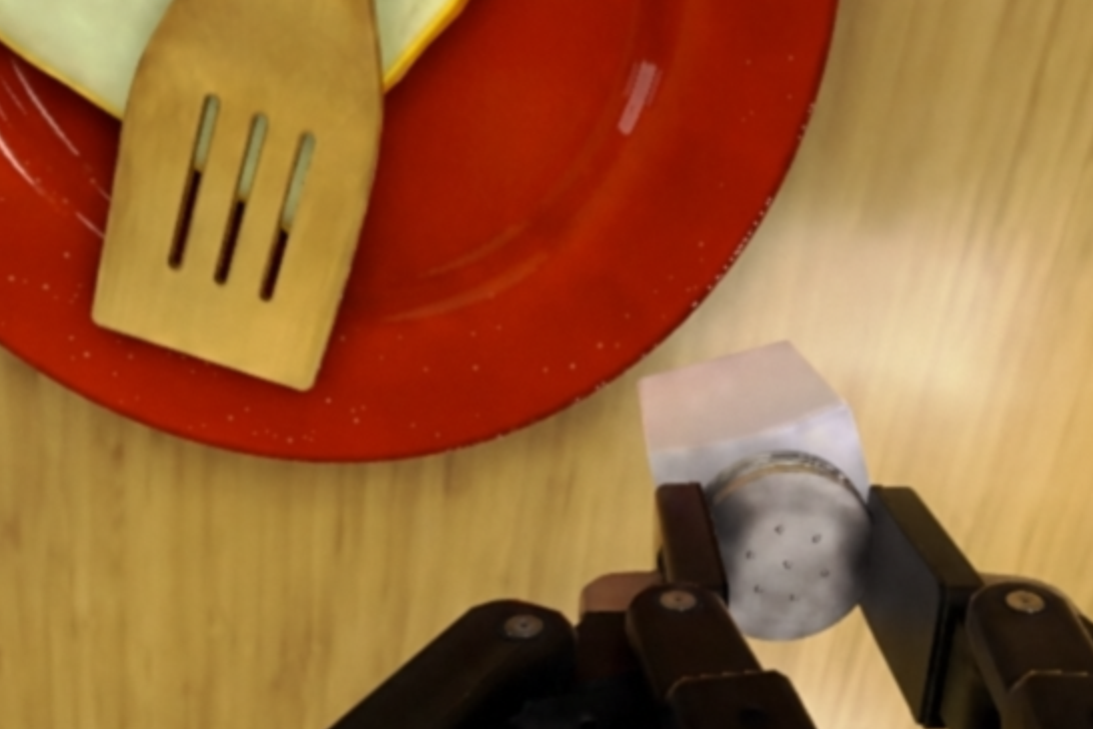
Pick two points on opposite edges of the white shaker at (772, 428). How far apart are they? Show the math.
True span ≈ 3.5 cm
Edges: (646, 447), (852, 417)
Span in pixels = √((852 - 646)² + (447 - 417)²) = 208 px
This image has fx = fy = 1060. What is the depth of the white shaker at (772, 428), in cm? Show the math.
Distance from the camera = focal length × true span / span in pixels = 1060 × 3.5 / 208 = 17.8 cm
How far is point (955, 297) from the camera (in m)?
0.305
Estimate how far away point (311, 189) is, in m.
0.265
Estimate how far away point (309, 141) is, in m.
0.264
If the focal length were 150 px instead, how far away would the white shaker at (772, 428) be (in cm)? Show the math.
Distance from the camera = focal length × true span / span in pixels = 150 × 3.5 / 208 = 2.5 cm
